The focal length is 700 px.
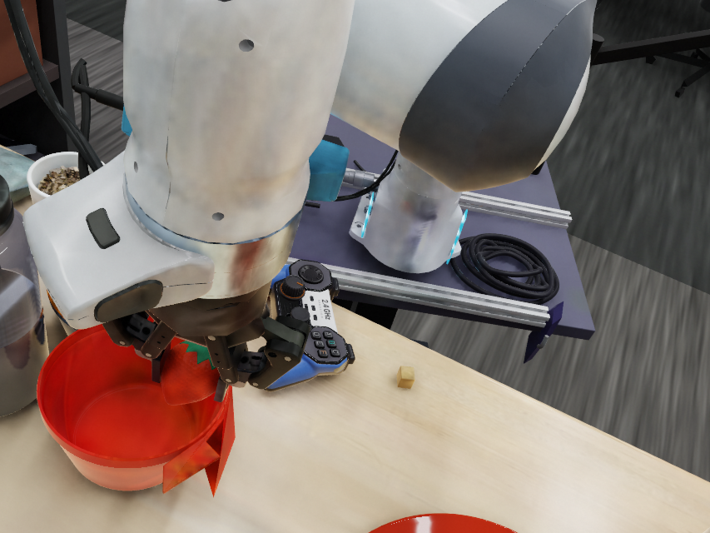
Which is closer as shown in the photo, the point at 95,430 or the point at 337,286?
the point at 95,430

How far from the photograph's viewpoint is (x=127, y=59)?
25.9 centimetres

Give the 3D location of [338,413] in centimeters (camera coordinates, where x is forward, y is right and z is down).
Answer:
(64.8, -1.6, 13.7)

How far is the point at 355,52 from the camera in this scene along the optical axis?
0.306m

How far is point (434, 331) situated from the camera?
217.4 cm

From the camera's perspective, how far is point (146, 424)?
1.955ft

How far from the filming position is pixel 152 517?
542mm

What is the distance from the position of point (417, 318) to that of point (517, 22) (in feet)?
6.336

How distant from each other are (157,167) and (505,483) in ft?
1.552

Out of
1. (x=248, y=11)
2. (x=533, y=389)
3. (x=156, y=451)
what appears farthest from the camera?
(x=533, y=389)

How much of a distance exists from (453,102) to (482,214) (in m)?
1.033

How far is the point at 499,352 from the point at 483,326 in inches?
4.34

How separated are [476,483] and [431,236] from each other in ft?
1.650

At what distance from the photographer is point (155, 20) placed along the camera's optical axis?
9.21 inches

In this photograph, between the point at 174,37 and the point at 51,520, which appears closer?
the point at 174,37

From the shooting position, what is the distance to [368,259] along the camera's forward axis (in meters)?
1.157

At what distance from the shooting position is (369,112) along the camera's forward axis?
1.060 ft

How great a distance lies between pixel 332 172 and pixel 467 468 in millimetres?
348

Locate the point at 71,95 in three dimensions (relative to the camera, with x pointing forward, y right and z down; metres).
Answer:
(1.427, -0.584, -0.352)

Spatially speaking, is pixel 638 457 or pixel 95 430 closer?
pixel 95 430

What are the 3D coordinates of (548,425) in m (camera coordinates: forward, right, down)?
(0.691, 0.191, 0.157)

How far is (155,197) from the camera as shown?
11.77 inches

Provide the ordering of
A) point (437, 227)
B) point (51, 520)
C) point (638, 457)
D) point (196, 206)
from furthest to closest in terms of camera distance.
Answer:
point (437, 227), point (638, 457), point (51, 520), point (196, 206)
